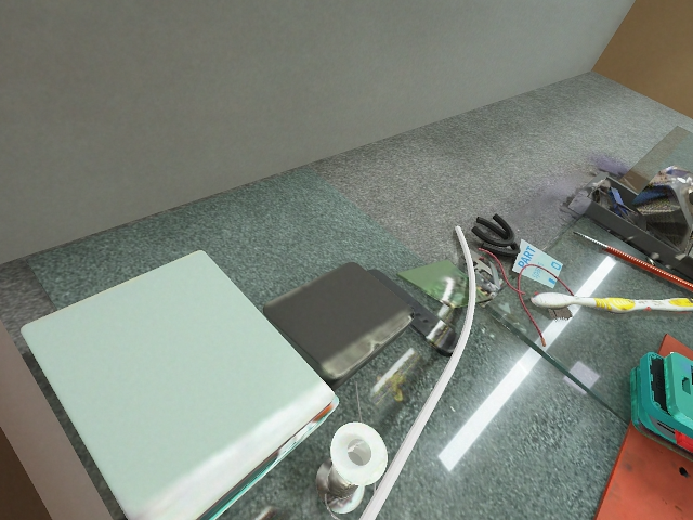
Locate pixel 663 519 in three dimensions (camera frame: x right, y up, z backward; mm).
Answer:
(165, -135, -217)

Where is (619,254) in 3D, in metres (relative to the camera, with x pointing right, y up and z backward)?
(0.251, 0.005, -0.382)

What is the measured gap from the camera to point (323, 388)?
0.609 ft

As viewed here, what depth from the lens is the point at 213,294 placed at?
0.207 metres

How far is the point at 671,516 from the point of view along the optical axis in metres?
0.219

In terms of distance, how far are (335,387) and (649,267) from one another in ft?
1.064

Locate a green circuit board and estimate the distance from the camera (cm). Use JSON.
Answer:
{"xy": [433, 277], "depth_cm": 30.5}

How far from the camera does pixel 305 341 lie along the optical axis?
0.223 meters

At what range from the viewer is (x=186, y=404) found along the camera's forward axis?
6.58 inches

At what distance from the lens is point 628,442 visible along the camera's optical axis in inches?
9.64

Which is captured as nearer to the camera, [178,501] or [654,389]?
[178,501]

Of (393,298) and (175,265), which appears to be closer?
(175,265)

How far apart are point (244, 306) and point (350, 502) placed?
4.07 inches

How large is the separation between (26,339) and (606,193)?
52.5cm

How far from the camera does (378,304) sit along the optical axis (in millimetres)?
253

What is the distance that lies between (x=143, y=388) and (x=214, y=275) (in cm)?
6.6

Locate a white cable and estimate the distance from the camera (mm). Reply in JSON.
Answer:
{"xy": [403, 454], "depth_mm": 171}

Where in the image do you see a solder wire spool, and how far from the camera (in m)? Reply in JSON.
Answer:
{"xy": [350, 471], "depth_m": 0.163}

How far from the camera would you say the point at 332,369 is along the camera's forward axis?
0.215 meters

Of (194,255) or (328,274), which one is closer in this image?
(194,255)
